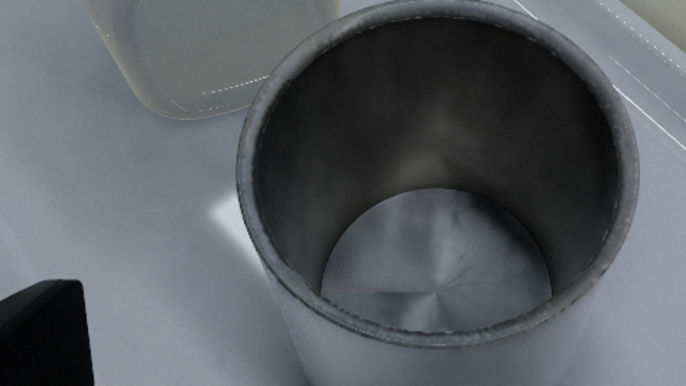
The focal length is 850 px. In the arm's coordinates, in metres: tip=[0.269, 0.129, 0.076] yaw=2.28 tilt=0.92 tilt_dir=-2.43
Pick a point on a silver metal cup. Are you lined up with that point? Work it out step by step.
Silver metal cup: pixel (458, 234)
Spot straight below the gripper: (433, 344)
Offset right in the image ≈ 0.006 m
Offset up in the image ≈ 0.049 m
Image right, in the arm's axes = (cos(yaw), sin(yaw)) = (cos(2.28), sin(2.28)) = (-0.651, 0.759)
Image up, in the arm's axes = (-sin(yaw), cos(yaw)) = (-0.759, -0.651)
Move = offset right × image right + offset up × image up = 0.006 × (-0.651, 0.759) + 0.049 × (-0.759, -0.651) = (-0.041, -0.027) m
New position = tip + move = (0.269, 0.129) + (-0.041, -0.027) = (0.228, 0.102) m
Distance to move = √((-0.041)² + (-0.027)²) = 0.049 m
Lined up (within 0.02 m)? 0.049 ≥ 0.02, so no
